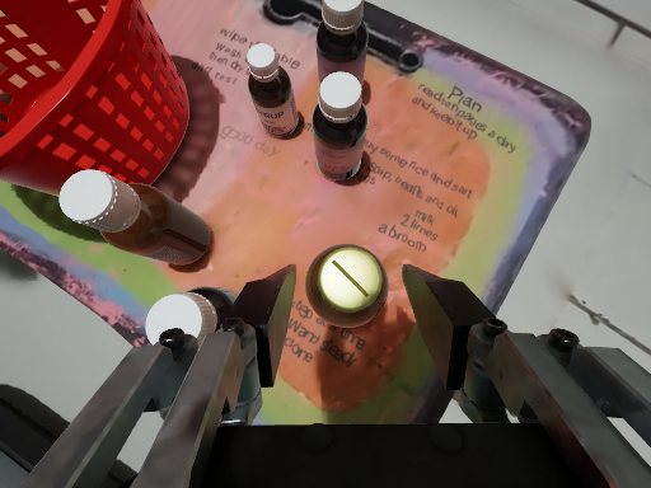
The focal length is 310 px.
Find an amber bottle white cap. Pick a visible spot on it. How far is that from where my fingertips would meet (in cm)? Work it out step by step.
Where the fingertips would meet: at (349, 269), depth ≈ 13.9 cm
Amber bottle white cap: at (160, 238), depth ≈ 21.0 cm
Ahead = object depth − fingertip depth = 21.0 − 13.9 = 7.1 cm
Right of the fingertips ≈ -12.3 cm
Down from the fingertips ≈ -1.5 cm
Total distance = √(ahead² + right² + down²) = √(7.1² + (-12.3)² + (-1.5)²) = 14.3 cm
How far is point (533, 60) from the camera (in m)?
0.631
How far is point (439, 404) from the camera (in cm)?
24.9
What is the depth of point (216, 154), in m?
0.299
